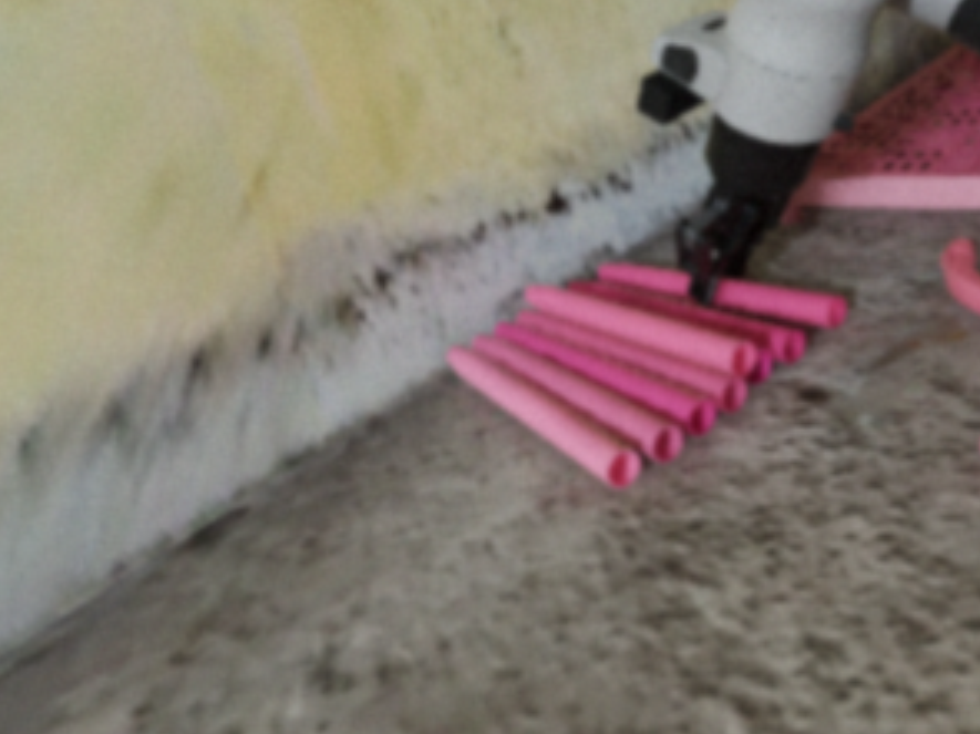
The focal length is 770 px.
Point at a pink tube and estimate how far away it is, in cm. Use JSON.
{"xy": [788, 310], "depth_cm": 57.5}
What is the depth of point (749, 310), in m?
0.606
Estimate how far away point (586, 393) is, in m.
0.519
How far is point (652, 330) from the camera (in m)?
0.549
